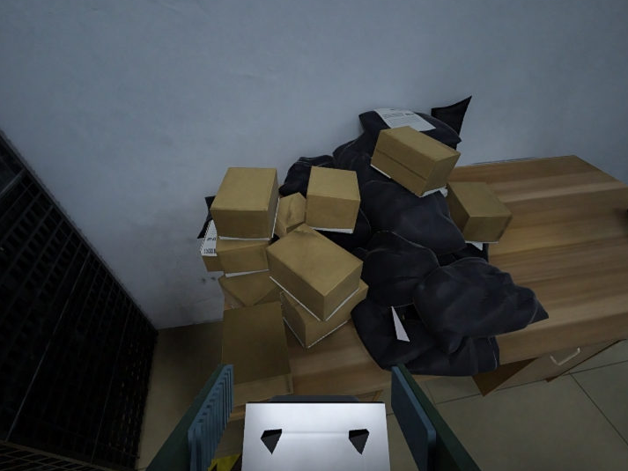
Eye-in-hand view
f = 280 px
(1) Which object, the black crate at (42, 452) or the brown box at (237, 195), has more distance to the camera?
Solution: the black crate
(2) Distance of the point at (588, 415) relative to the brown box at (237, 195)?
Solution: 150.1cm
(3) Check which of the point at (411, 114) and the black parcel at (489, 299) is farther from the camera.
Solution: the point at (411, 114)
